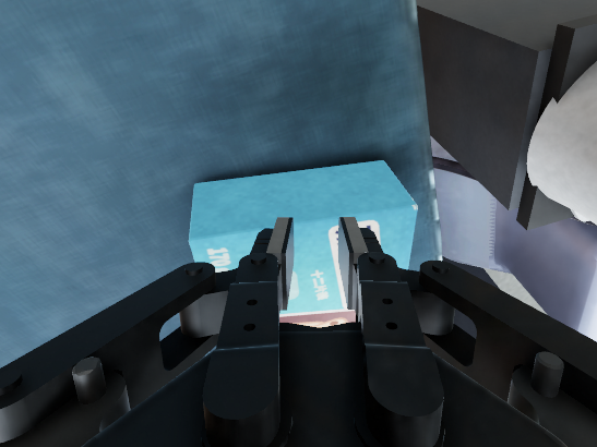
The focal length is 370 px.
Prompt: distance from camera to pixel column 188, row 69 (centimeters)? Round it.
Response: Around 20 cm

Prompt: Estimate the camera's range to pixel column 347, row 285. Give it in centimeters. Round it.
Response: Around 13 cm

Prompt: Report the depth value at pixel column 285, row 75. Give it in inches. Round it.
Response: Around 8 in

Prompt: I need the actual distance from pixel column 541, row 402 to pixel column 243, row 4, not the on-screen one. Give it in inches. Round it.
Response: Around 8 in

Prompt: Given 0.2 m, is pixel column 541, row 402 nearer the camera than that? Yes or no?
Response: Yes

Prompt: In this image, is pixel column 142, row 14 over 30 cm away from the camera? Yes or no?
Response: No

